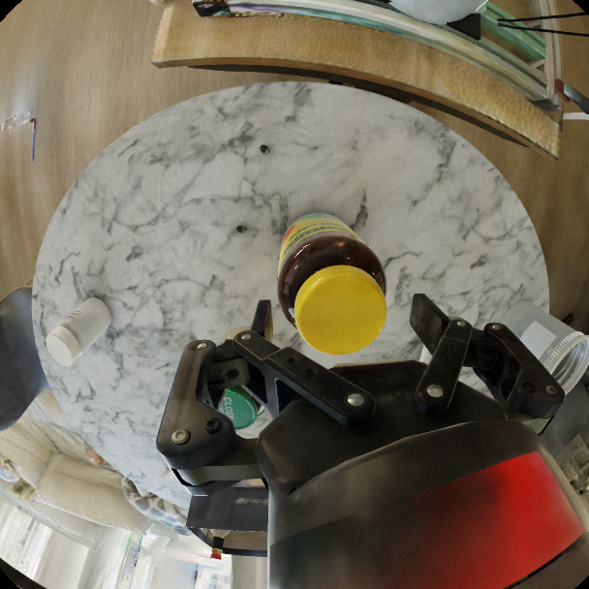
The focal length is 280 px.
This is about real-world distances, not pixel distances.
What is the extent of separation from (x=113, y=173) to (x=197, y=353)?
28.7cm

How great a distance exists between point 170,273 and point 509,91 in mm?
532

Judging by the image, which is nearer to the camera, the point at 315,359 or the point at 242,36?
the point at 242,36

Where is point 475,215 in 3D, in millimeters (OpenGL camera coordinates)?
(226, 99, -288)

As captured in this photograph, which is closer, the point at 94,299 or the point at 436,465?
the point at 436,465

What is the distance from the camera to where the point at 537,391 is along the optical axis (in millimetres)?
67

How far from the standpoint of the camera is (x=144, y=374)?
38.1cm

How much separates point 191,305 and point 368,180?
0.840 feet

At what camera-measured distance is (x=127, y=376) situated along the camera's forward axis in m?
0.384

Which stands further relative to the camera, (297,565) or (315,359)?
(315,359)

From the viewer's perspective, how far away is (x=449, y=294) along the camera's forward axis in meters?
0.332

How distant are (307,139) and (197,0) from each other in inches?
8.87

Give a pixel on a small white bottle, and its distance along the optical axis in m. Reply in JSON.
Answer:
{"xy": [97, 320], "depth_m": 0.302}

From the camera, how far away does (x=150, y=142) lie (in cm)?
24.9

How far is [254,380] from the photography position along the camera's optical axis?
0.118m

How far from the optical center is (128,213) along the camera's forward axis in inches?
11.08

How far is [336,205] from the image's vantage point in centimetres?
28.7

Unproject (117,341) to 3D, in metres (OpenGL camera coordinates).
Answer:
(-0.265, -0.070, -0.356)
